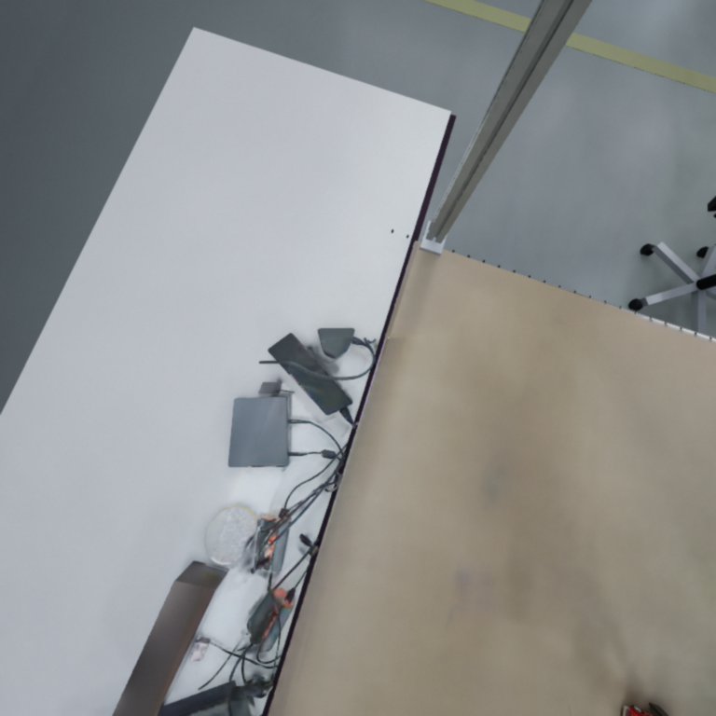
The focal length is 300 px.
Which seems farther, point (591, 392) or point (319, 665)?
point (591, 392)

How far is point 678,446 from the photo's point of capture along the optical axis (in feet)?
2.356

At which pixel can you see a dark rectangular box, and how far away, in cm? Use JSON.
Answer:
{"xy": [144, 699], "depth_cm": 53.8}

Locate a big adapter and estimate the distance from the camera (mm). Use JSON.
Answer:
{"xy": [329, 403], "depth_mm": 658}

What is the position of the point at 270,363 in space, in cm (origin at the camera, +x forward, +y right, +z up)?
(67.7, -19.4, -1.1)

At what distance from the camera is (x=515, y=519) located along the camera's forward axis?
675 millimetres

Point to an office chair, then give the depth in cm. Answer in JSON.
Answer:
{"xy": [704, 282], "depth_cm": 144.8}

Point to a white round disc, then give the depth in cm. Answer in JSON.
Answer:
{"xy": [225, 533], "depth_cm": 62.6}

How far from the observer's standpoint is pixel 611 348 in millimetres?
745

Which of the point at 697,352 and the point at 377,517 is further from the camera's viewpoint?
the point at 697,352

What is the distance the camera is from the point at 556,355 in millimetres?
735

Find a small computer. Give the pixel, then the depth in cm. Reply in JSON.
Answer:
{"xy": [265, 441], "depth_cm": 65.4}

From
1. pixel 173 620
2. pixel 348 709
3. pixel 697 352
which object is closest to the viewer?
pixel 173 620

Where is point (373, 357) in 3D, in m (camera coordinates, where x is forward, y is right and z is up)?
(0.679, 0.034, 0.001)

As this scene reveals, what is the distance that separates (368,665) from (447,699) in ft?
0.567

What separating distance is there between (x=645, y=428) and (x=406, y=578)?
65.7cm

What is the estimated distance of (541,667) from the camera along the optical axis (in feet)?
2.082

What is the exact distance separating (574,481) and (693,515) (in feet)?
0.931

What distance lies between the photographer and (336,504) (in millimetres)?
660

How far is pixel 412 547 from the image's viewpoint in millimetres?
656

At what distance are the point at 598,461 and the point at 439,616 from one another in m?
0.493

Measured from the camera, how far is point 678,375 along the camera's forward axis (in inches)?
29.28

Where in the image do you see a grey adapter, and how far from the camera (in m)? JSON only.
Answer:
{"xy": [343, 338], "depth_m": 0.696}
